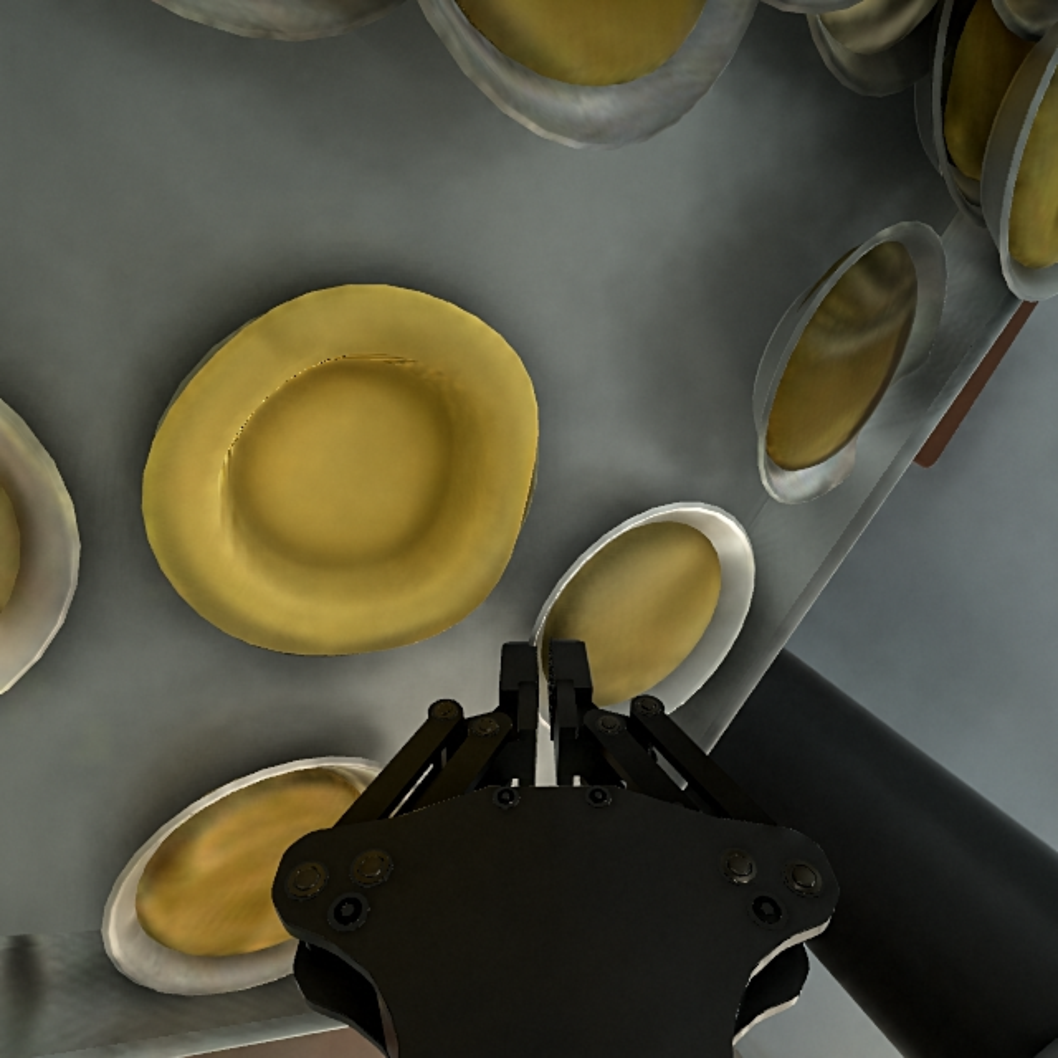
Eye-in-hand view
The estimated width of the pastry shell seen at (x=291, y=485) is seven centimetres.
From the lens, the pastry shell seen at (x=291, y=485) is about fourteen centimetres away.
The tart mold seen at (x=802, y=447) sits eighteen centimetres from the camera.
